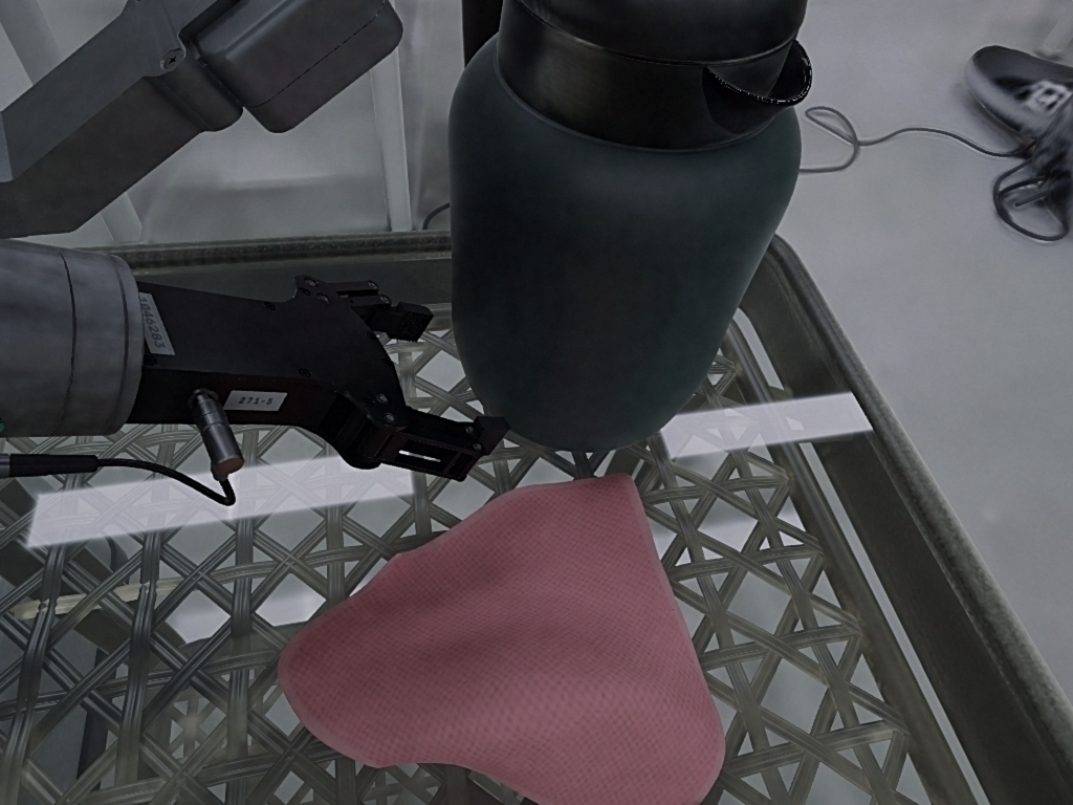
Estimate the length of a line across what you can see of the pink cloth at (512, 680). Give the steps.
Real span ≈ 14.4 cm
Opposite edges: (330, 747), (684, 618)
Span in pixels = √((684 − 330)² + (747 − 618)²) = 377 px
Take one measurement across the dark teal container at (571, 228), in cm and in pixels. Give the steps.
Real span ≈ 12.2 cm
Opposite edges: (450, 216), (766, 249)
Span in pixels = √((766 − 450)² + (249 − 216)²) = 318 px
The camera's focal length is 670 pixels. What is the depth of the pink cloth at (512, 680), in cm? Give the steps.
Distance from the camera = focal length × real span / span in pixels = 670 × 14.4 / 377 = 25.6 cm
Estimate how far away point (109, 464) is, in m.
0.239
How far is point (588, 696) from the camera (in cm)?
23.0
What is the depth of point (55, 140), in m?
0.149
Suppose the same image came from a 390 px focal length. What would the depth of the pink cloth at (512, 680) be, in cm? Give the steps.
Distance from the camera = focal length × real span / span in pixels = 390 × 14.4 / 377 = 14.9 cm
